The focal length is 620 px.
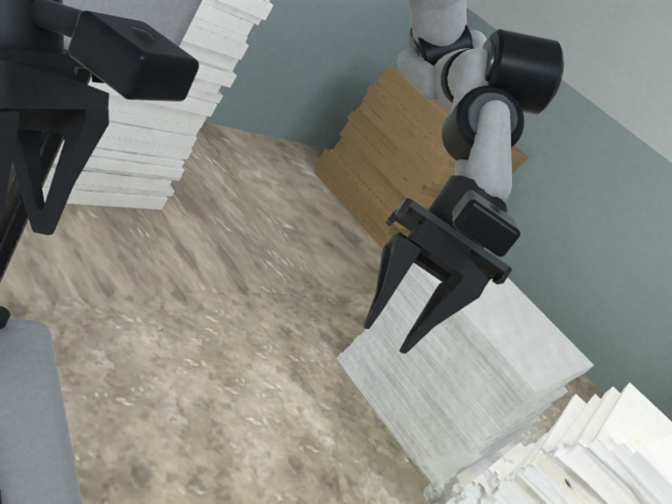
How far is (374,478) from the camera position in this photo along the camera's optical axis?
1769 millimetres

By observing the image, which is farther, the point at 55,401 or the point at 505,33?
the point at 55,401

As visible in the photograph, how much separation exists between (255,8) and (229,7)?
8.5cm

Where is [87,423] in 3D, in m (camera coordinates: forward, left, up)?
(1.375, 0.554, -0.382)

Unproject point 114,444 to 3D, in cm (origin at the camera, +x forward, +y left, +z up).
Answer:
(137.5, 49.3, -42.7)

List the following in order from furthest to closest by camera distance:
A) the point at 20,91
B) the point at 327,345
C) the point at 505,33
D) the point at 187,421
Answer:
the point at 327,345, the point at 187,421, the point at 505,33, the point at 20,91

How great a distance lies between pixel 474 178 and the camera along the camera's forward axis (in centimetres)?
50.0

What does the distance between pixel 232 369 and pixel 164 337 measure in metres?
0.212

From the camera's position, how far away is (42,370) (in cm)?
118.5

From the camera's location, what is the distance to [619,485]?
4.742 ft

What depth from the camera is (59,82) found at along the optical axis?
32.1cm

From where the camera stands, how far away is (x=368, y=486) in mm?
1732

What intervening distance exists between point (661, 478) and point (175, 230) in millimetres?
1610

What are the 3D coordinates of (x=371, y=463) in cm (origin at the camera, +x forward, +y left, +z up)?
(181.1, -10.4, -61.9)

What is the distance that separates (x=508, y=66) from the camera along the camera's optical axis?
50.8 centimetres

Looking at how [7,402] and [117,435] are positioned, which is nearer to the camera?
[7,402]

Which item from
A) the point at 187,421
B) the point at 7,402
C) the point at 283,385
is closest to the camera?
the point at 7,402

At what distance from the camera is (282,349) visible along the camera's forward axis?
198.4 centimetres

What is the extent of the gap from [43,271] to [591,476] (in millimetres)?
1480

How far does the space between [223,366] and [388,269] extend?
4.493 ft

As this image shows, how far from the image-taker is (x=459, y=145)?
52.1 cm

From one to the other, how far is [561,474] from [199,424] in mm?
898

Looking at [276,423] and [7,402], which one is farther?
[276,423]
